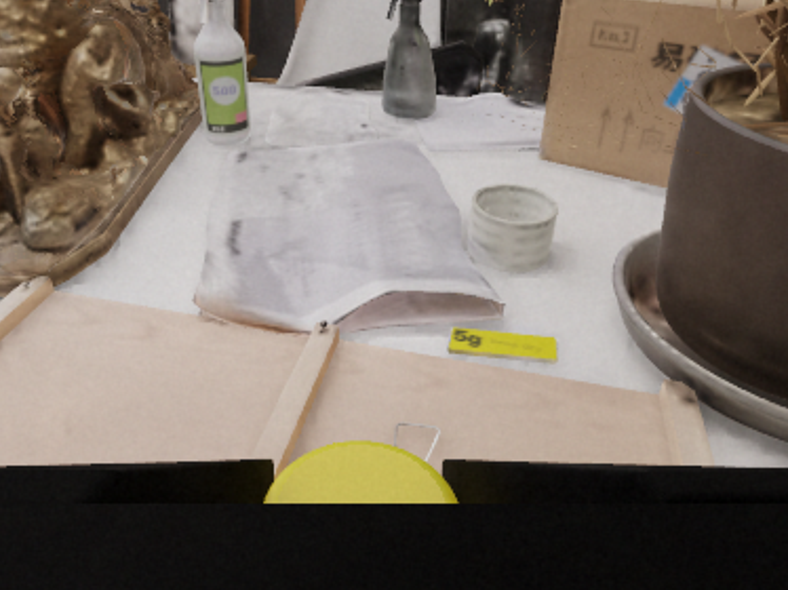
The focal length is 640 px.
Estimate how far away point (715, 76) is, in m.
0.509
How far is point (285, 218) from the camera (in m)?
0.703
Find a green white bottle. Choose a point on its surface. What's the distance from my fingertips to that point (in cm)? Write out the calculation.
Where the fingertips would meet: pixel (357, 498), depth: about 11.4 cm
Green white bottle: pixel (226, 57), depth: about 83.1 cm
Forward = object depth - fingertip depth = 83.1 - 11.4 = 71.7 cm
Right of the fingertips: about -15.6 cm
Down from the fingertips: about -25.3 cm
Distance = sqrt(forward^2 + right^2 + down^2) = sqrt(71.7^2 + (-15.6)^2 + (-25.3)^2) = 77.6 cm
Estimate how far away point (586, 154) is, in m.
0.812
